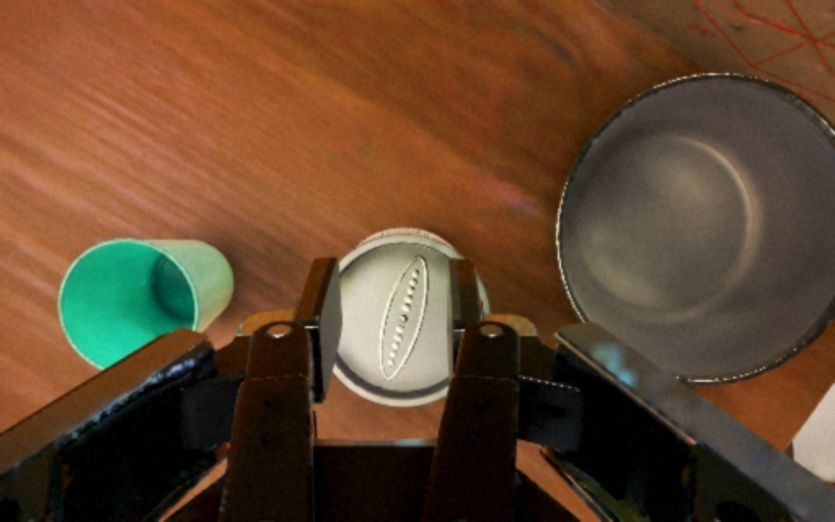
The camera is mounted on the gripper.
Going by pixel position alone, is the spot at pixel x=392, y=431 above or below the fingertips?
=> Below.
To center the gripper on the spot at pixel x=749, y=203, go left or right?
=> Right.
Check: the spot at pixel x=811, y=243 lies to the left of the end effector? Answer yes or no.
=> No.
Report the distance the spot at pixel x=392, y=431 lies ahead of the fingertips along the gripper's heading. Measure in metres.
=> Approx. 0.082 metres.
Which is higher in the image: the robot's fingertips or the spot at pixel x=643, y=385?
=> The robot's fingertips.
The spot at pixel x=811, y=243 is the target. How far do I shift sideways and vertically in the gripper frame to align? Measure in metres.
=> 0.170 metres to the right; 0.022 metres down.
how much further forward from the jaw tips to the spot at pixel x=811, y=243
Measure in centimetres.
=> Approx. 8.6 centimetres.
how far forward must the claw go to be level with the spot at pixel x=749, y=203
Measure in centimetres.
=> Approx. 11.6 centimetres.
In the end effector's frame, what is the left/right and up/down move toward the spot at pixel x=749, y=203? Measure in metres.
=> 0.157 metres to the right; 0.014 metres down.
